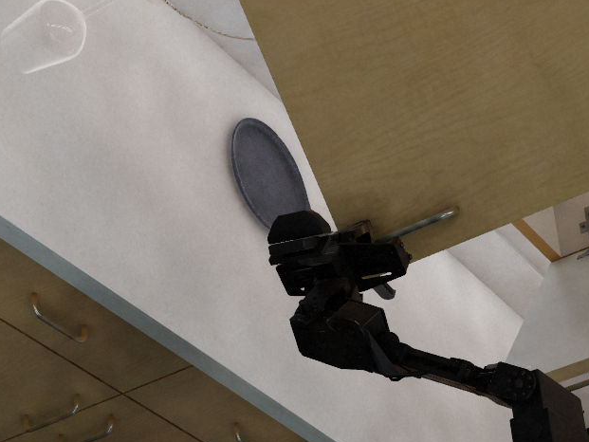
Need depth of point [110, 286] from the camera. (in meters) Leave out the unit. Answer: 2.04
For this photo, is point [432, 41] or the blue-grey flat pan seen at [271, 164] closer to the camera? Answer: point [432, 41]
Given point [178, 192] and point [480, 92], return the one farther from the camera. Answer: point [178, 192]
